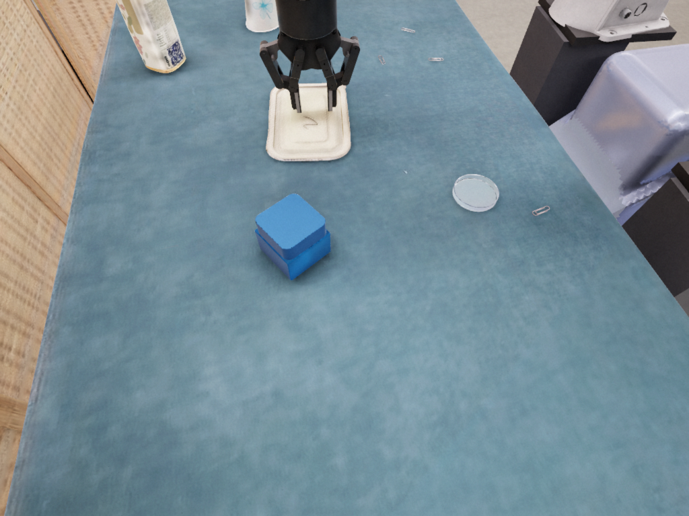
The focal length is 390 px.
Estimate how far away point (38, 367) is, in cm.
39.8
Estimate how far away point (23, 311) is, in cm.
76.3
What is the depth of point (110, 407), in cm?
37.8
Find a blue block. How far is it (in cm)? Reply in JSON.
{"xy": [291, 239], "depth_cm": 41.5}
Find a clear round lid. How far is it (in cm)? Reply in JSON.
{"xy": [464, 188], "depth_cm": 53.5}
